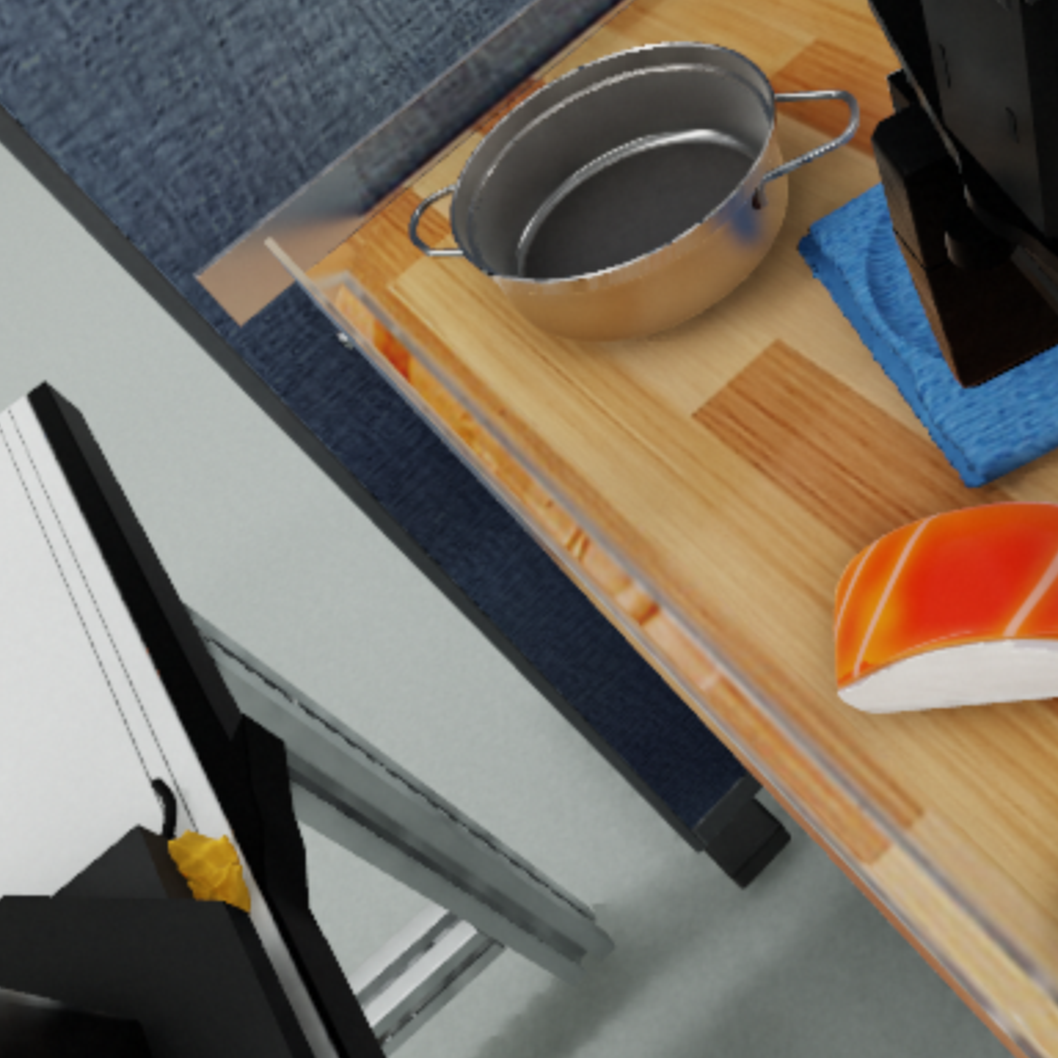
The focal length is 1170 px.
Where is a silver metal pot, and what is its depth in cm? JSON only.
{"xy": [555, 188], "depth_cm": 38.3}
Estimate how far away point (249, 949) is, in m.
0.245
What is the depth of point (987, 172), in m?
0.142
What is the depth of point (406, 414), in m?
0.469
